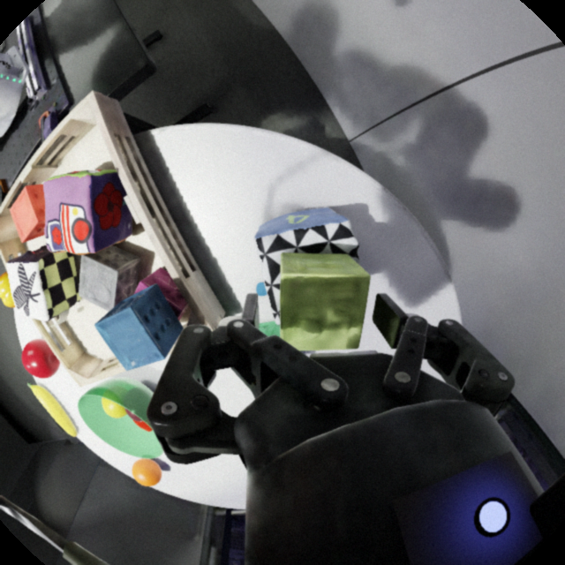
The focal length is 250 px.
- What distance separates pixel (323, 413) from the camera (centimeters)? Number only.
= 7.1
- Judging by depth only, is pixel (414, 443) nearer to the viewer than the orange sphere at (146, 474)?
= Yes
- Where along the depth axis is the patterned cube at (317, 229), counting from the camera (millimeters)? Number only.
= 189
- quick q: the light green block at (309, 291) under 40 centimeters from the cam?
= Yes
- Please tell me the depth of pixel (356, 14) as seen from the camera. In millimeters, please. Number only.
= 404
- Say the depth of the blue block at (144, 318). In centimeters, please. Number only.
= 19.2
